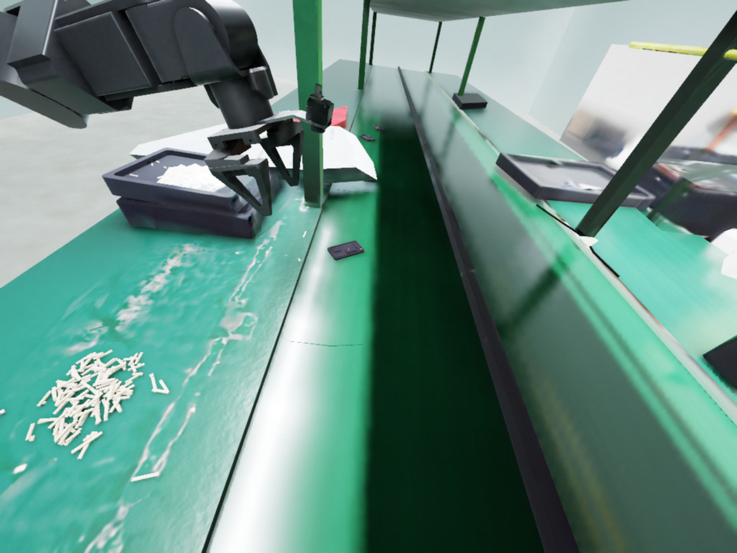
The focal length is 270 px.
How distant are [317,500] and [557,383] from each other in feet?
1.15

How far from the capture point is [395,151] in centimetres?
104.3

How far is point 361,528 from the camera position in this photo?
25.3 centimetres

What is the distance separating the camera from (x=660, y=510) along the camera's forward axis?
11.33 inches

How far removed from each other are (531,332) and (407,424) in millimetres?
273

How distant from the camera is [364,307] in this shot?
0.45 meters

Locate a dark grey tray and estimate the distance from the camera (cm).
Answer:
[149, 185], 47.9 cm

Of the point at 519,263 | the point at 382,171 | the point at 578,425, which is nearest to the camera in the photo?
the point at 578,425

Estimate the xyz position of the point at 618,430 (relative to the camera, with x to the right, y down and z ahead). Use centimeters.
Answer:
(32.3, 19.8, 34.5)

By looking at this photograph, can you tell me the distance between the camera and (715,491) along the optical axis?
30.6cm

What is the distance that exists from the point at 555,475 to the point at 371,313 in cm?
29.7

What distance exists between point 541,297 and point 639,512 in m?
0.32

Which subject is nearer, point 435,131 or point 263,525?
point 263,525

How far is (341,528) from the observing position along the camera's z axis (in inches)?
9.89

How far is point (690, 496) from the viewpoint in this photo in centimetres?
30.0

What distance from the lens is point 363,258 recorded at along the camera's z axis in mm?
544

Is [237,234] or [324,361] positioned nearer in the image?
[324,361]

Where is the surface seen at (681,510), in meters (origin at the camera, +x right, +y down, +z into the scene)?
(0.338, 0.253, 0.289)
